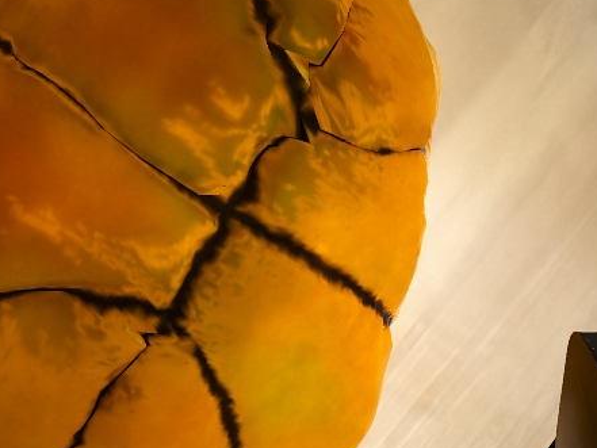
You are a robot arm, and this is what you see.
> Tell me how far it is between point (529, 81) and point (295, 209). [inches]
9.8
> What distance is there between point (152, 241) and point (111, 113) in inches?
0.7
> Work out how far point (529, 81) is from the camera's viewpoint. [inches]
14.7
> How far are point (87, 25) and point (321, 152) from each other in inches?
1.5
